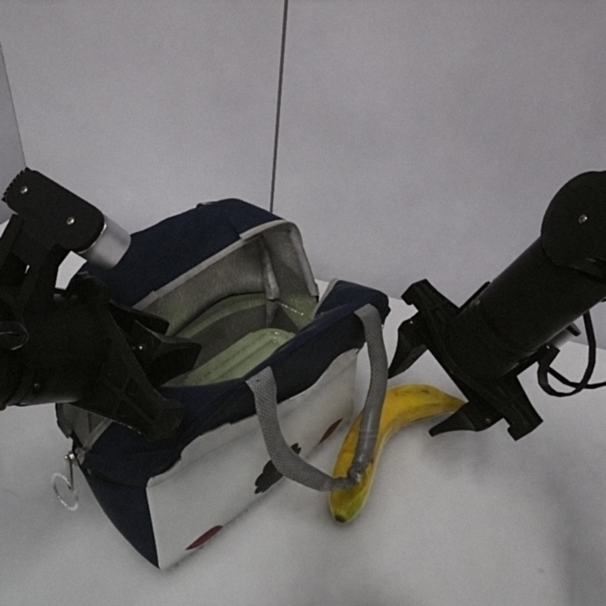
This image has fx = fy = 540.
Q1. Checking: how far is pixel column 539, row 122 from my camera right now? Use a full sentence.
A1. The estimated depth of pixel column 539, row 122 from the camera is 0.582 meters.

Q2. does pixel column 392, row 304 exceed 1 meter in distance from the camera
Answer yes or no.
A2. No

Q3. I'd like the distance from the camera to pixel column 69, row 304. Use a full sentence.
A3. The image puts pixel column 69, row 304 at a depth of 0.299 meters.

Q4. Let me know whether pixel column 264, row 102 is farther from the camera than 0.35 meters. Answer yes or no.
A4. Yes

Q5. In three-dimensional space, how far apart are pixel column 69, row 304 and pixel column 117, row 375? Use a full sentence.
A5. distance from pixel column 69, row 304 to pixel column 117, row 375 is roughly 0.047 meters

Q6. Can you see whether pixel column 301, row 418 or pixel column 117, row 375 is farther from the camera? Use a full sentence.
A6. Of pixel column 301, row 418 and pixel column 117, row 375, the camera is farther from pixel column 301, row 418.

